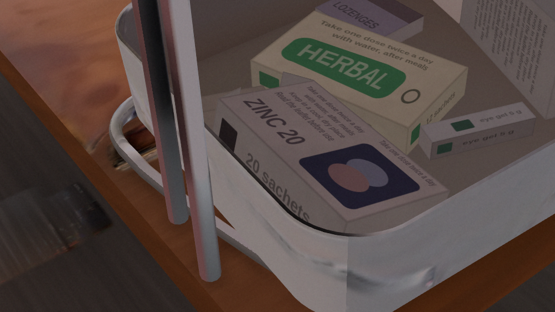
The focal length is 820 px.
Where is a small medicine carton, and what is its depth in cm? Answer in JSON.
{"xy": [499, 120], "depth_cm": 61.1}
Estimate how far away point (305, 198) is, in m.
0.52
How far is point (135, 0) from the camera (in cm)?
50.3
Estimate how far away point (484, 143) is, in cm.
61.3
